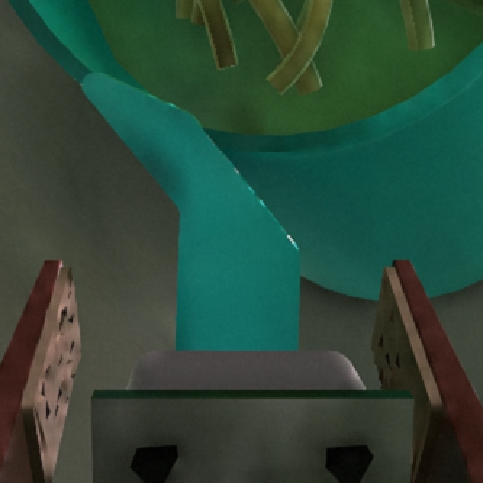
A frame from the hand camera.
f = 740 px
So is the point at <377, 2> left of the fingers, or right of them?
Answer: right
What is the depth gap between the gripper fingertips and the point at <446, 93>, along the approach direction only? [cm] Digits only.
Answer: 3.7
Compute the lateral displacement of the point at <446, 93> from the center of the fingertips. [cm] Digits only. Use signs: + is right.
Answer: +5.1
